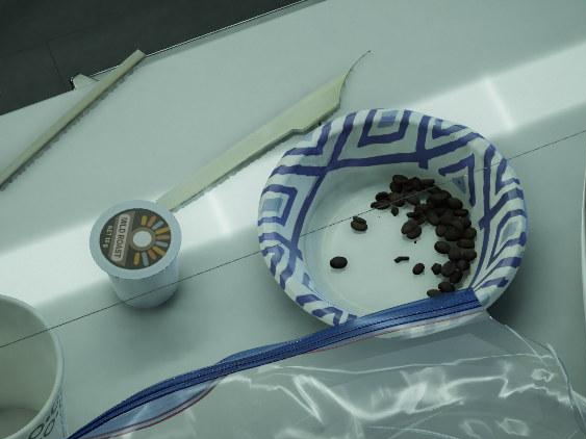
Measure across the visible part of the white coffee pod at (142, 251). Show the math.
True size ≈ 6.2 cm
Edge pixels: (112, 206), (172, 294)
Size in pixels = √((172 - 112)² + (294 - 206)²) = 107 px
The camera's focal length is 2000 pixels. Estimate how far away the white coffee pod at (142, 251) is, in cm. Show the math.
Distance from the camera = focal length · true size / size in pixels = 2000 · 6.2 / 107 = 115.9 cm
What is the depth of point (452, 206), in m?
1.162
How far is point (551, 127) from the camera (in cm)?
119.5
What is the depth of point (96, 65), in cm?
228.3
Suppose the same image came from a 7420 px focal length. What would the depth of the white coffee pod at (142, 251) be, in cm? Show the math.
Distance from the camera = focal length · true size / size in pixels = 7420 · 6.2 / 107 = 429.9 cm
